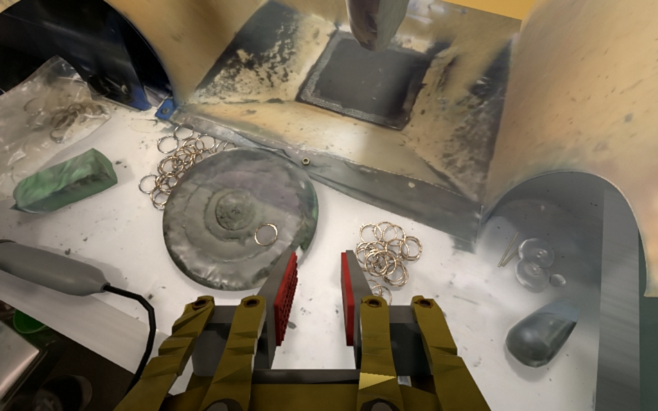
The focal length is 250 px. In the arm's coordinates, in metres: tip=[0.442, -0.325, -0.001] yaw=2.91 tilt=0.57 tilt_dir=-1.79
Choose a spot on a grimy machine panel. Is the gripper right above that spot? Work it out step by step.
Grimy machine panel: pixel (459, 94)
Spot straight below the gripper: (321, 275)
Offset right in the image ~ 0.160 m
Offset up in the image ~ 0.209 m
Image right, in the arm's axes = (cos(yaw), sin(yaw)) = (cos(2.91), sin(2.91)) = (-0.973, 0.230)
Image up, in the arm's axes = (-sin(yaw), cos(yaw)) = (-0.230, -0.973)
Move = offset right * image right + offset up * image up = 0.160 * (-0.973, 0.230) + 0.209 * (-0.230, -0.973) = (-0.204, -0.167) m
New position = tip + move = (0.442, -0.325) + (-0.204, -0.167) = (0.238, -0.492) m
Distance to move = sqrt((-0.204)**2 + (-0.167)**2) = 0.264 m
Lined up (within 0.02 m)? 0.264 >= 0.02, so no
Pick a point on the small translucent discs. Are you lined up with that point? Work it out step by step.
Small translucent discs: pixel (526, 270)
Spot straight below the gripper: (321, 275)
Offset right in the image ~ 0.165 m
Offset up in the image ~ 0.003 m
Image right, in the arm's axes = (cos(yaw), sin(yaw)) = (cos(2.91), sin(2.91)) = (-0.973, 0.230)
Image up, in the arm's axes = (-sin(yaw), cos(yaw)) = (-0.230, -0.973)
Move = offset right * image right + offset up * image up = 0.165 * (-0.973, 0.230) + 0.003 * (-0.230, -0.973) = (-0.161, 0.035) m
New position = tip + move = (0.442, -0.325) + (-0.161, 0.035) = (0.281, -0.290) m
Distance to move = sqrt((-0.161)**2 + 0.035**2) = 0.165 m
Lined up (within 0.02 m)? 0.165 >= 0.02, so no
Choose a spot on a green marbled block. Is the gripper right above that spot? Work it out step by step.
Green marbled block: pixel (87, 179)
Spot straight below the gripper: (321, 275)
Offset right in the image ~ -0.203 m
Offset up in the image ~ 0.078 m
Image right, in the arm's axes = (cos(yaw), sin(yaw)) = (cos(2.91), sin(2.91)) = (-0.973, 0.230)
Image up, in the arm's axes = (-sin(yaw), cos(yaw)) = (-0.230, -0.973)
Move = offset right * image right + offset up * image up = -0.203 * (-0.973, 0.230) + 0.078 * (-0.230, -0.973) = (0.180, -0.123) m
New position = tip + move = (0.442, -0.325) + (0.180, -0.123) = (0.622, -0.448) m
Distance to move = sqrt(0.180**2 + (-0.123)**2) = 0.218 m
Lined up (within 0.02 m)? 0.218 >= 0.02, so no
